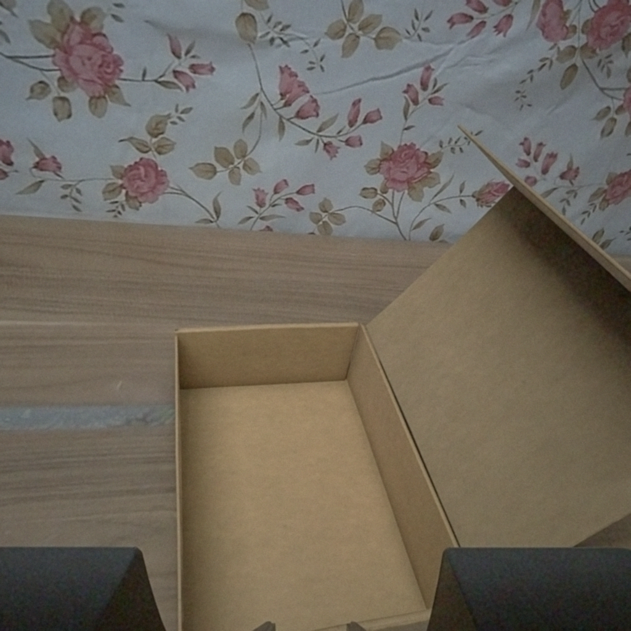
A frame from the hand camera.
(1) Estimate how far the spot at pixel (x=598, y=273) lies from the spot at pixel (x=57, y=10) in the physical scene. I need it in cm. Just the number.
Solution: 45.6
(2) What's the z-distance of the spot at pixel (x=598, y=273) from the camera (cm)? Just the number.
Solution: 25.4
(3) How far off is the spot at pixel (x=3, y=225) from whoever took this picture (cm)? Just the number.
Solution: 51.0
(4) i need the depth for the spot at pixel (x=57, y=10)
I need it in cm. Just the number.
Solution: 41.3
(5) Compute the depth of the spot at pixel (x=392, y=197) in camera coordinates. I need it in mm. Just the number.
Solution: 592
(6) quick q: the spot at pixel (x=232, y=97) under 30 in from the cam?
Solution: yes
